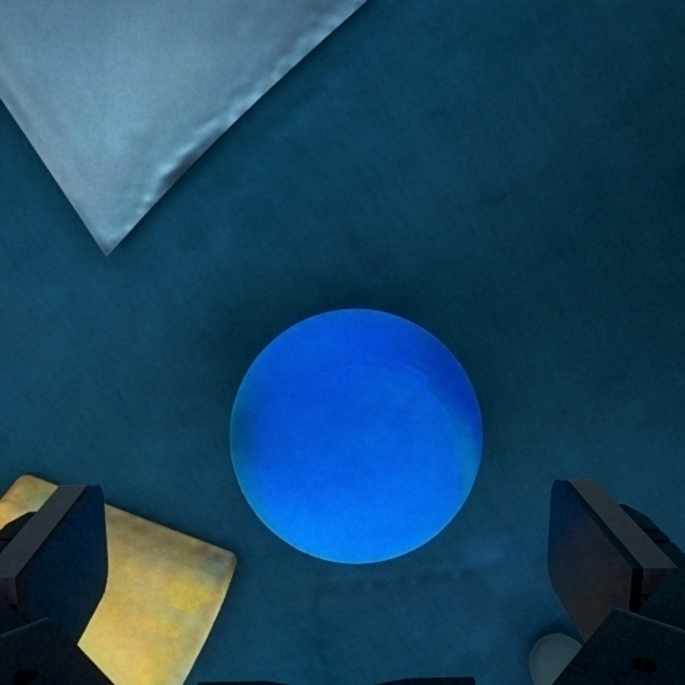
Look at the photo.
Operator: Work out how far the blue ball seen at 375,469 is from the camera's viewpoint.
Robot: 16.1 cm or so.
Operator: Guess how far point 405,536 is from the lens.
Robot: Roughly 17.1 cm from the viewpoint.
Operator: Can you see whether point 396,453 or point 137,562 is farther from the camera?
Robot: Probably point 137,562.
